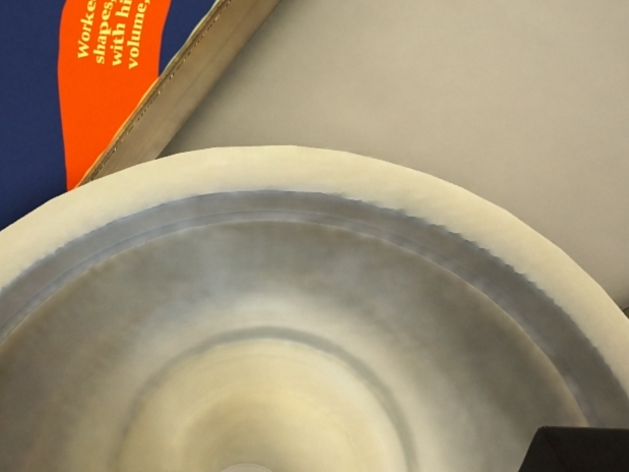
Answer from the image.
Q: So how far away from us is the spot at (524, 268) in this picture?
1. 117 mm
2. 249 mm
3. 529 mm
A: 1
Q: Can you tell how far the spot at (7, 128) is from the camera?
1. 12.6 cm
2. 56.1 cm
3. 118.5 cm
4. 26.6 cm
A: 1
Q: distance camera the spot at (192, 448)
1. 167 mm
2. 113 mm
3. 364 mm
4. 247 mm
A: 1
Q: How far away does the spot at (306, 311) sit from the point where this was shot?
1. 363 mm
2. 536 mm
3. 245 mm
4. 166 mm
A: 4
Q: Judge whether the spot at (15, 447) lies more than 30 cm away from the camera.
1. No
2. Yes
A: 1
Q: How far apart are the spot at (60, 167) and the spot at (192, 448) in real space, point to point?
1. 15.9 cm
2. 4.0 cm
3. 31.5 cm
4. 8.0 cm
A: 4
